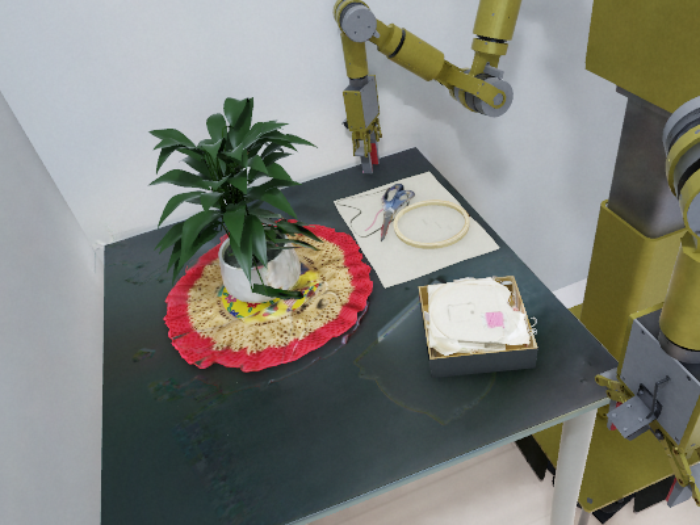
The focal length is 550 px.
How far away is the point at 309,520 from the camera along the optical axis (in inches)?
28.57

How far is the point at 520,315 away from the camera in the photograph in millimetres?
856

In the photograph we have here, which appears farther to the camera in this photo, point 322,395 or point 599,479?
point 599,479

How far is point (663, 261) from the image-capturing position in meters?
1.00

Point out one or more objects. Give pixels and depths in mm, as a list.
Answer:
- plant (240, 154): 783 mm
- wooden embroidery hoop (403, 239): 1100 mm
- blue handled scissors (389, 211): 1182 mm

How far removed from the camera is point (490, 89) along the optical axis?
3.539ft

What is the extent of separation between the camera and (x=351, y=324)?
0.96 metres

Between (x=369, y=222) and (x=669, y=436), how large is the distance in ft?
2.53

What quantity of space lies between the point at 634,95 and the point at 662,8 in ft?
0.46

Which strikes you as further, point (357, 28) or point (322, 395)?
point (357, 28)

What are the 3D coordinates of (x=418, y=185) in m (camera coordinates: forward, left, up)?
(1.253, -0.157, 0.176)

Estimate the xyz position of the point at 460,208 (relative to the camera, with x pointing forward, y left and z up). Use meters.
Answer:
(1.151, -0.233, 0.115)

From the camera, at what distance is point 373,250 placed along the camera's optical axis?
1.10m

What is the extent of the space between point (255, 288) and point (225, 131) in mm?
271

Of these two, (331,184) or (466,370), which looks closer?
(466,370)

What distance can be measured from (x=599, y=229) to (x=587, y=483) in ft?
1.81

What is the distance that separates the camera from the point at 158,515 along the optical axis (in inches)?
29.64

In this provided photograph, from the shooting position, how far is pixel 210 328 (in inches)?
39.29
